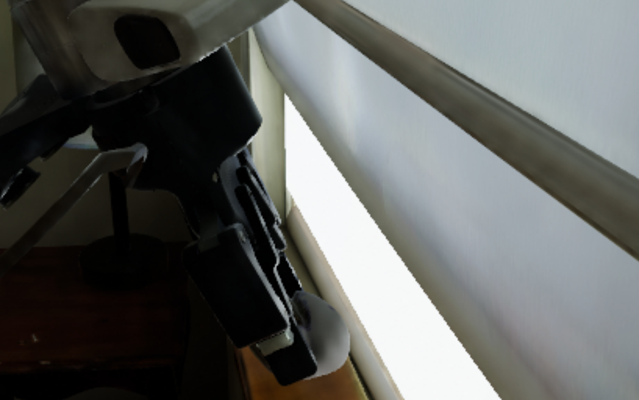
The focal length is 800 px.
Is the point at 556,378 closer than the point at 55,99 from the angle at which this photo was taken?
Yes

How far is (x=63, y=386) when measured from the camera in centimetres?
117.7

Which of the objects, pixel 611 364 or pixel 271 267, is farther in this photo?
pixel 271 267

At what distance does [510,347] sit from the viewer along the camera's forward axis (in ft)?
1.311

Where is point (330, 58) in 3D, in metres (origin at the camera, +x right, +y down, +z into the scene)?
(0.009, -0.115, 0.644)

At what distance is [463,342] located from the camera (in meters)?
0.469

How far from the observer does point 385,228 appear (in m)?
0.593

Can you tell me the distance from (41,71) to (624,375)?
0.973m

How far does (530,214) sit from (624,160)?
0.248 ft

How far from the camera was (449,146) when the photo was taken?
433mm

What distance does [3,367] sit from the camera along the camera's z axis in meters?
1.120

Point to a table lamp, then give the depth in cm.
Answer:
[127,269], 130.7 cm

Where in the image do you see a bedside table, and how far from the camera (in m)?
(39, 327), 1.207 m

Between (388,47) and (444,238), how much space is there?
0.119 metres

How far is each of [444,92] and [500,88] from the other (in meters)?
0.046

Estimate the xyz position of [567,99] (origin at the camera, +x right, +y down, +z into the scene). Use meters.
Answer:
(0.096, -0.039, 0.312)

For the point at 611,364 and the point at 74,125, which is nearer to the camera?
the point at 611,364

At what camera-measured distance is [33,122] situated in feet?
1.138

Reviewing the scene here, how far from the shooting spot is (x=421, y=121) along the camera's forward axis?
0.468 metres
